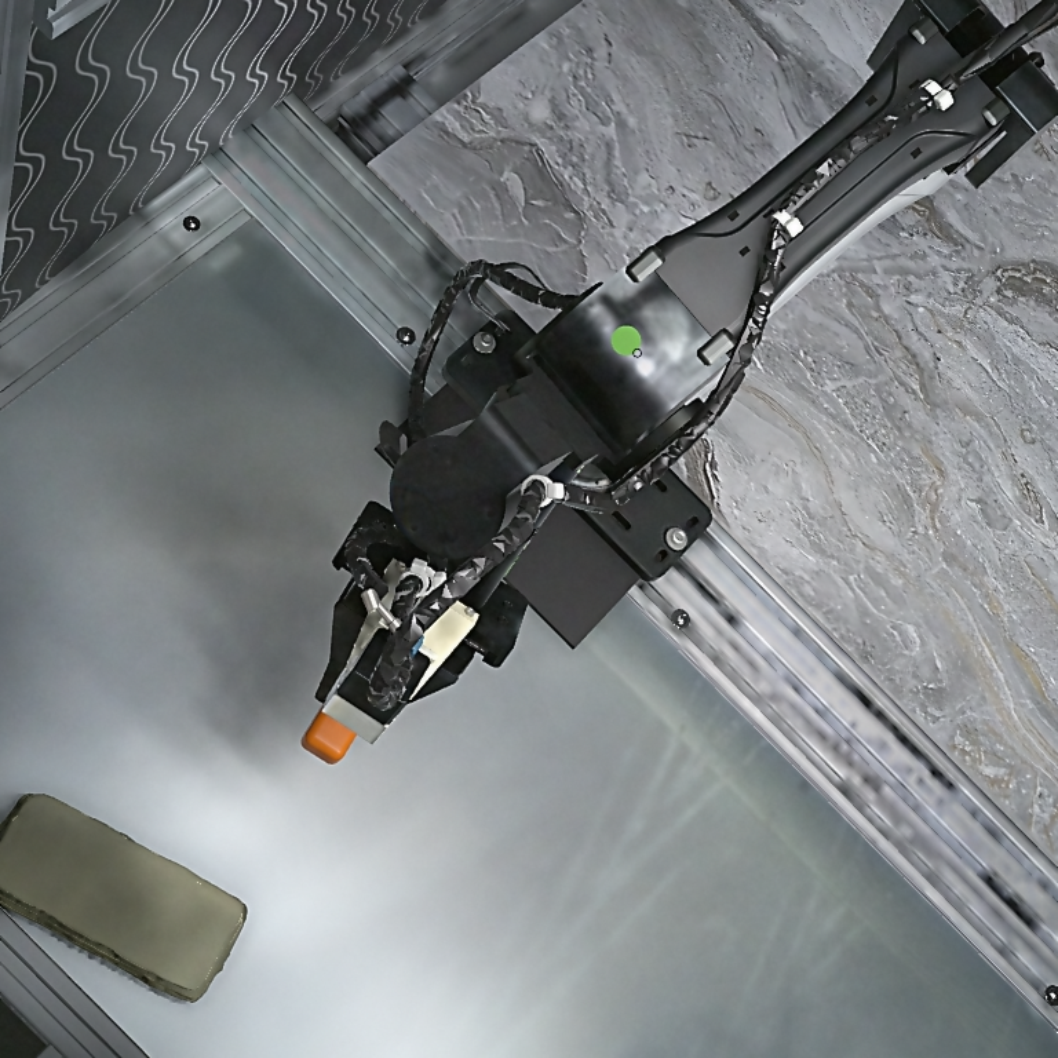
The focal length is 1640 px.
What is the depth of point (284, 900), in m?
0.937
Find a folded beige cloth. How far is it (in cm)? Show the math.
Pixel: (126, 886)
Edge pixels: (82, 949), (140, 844)
Apparent span = √((140 − 82)² + (949 − 844)²) = 120 px
Real span ≈ 6.2 cm
Depth = focal length × real span / apparent span = 1640 × 6.2 / 120 = 84.7 cm
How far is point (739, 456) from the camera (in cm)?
114.2
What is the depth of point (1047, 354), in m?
1.265
